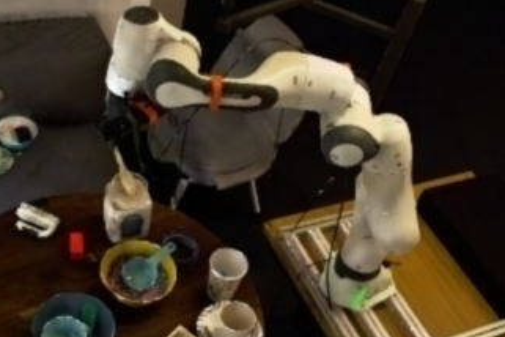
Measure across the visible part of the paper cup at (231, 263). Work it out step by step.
Real size ≈ 8.7 cm
Edges: (209, 263), (246, 263)
Size in the image = 246 − 209 = 37 px
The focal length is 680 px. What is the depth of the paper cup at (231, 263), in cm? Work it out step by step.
Distance from the camera = focal length × real size / size in the image = 680 × 8.7 / 37 = 159.9 cm
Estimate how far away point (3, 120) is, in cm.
283.8
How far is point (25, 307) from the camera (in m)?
1.53
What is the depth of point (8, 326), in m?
1.50
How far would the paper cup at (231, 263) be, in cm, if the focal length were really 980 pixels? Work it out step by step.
Distance from the camera = focal length × real size / size in the image = 980 × 8.7 / 37 = 230.4 cm
